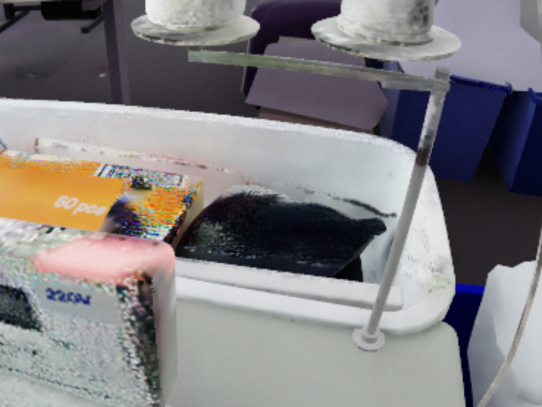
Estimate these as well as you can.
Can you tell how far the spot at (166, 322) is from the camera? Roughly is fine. 18 centimeters.
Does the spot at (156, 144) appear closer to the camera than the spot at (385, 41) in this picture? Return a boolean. False
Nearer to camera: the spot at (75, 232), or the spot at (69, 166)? The spot at (75, 232).
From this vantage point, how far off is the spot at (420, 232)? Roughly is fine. 64 centimeters.
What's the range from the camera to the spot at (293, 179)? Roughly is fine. 82 centimeters.
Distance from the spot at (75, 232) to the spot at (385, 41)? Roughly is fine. 19 centimeters.
